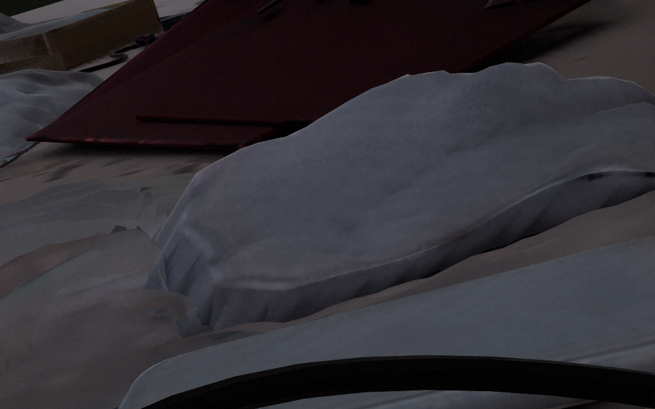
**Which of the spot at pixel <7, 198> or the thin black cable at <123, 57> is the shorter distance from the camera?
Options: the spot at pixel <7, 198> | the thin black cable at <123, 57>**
the spot at pixel <7, 198>

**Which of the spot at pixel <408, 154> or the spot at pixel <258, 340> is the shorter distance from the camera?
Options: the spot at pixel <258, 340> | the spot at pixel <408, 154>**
the spot at pixel <258, 340>

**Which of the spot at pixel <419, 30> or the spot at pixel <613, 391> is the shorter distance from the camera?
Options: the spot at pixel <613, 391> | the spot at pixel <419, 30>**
the spot at pixel <613, 391>

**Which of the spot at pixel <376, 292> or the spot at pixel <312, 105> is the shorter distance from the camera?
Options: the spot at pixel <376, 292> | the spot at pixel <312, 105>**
the spot at pixel <376, 292>

